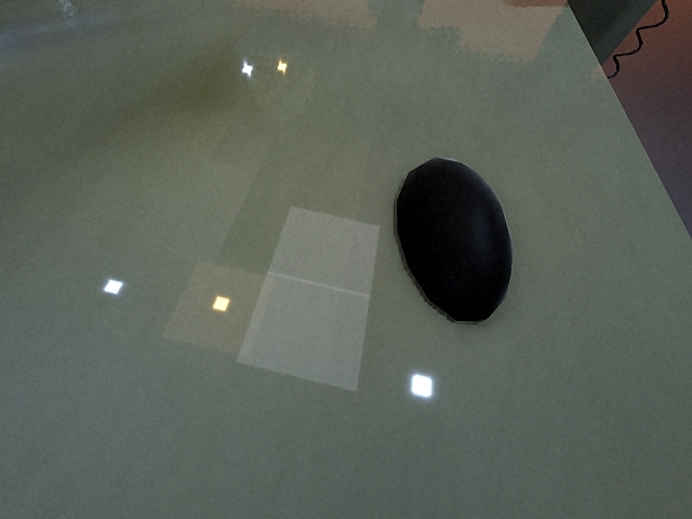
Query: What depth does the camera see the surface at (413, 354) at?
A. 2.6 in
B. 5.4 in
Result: B.
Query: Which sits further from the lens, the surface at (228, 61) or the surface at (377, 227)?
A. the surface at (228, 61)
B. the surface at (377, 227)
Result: A.
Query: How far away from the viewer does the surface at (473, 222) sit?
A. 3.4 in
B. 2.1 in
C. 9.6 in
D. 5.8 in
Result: D.
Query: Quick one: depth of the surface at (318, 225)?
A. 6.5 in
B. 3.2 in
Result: A.
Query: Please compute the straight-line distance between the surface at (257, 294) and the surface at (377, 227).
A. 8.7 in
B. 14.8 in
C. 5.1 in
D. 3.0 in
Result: D.
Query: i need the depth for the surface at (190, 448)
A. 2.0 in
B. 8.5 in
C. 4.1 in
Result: C.
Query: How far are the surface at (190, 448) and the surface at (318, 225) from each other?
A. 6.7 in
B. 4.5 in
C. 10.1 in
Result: B.
